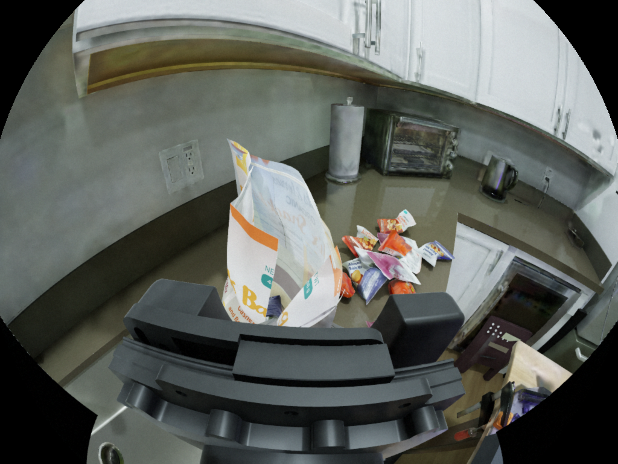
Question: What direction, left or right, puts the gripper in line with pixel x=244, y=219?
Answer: left

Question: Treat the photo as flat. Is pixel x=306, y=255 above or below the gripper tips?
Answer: above

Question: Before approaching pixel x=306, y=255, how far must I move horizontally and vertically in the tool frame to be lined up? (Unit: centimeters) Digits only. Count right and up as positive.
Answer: 0.3, -1.2

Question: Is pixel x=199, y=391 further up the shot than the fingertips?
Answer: no

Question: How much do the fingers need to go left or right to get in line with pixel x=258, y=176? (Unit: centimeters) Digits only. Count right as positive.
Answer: -5.4

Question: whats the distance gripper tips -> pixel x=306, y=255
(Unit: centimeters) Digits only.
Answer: 11.5

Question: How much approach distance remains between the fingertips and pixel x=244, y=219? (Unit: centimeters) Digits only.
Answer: 0.6

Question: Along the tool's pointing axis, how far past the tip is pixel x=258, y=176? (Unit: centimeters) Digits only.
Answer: 14.9

